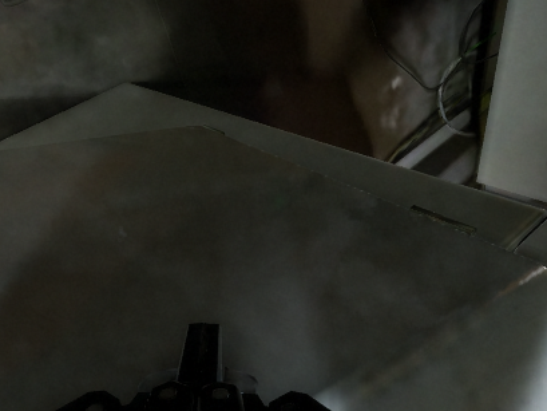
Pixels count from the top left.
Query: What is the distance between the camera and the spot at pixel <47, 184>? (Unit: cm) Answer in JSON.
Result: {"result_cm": 31.2}
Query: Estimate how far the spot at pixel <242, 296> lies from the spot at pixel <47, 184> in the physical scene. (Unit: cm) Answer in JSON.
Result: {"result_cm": 21.7}
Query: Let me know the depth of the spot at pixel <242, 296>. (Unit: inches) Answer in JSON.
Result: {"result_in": 7.6}
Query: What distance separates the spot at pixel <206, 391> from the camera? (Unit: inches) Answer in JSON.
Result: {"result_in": 4.1}
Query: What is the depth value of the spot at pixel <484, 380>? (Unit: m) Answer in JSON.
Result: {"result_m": 0.190}
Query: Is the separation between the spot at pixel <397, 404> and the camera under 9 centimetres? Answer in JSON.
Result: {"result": false}
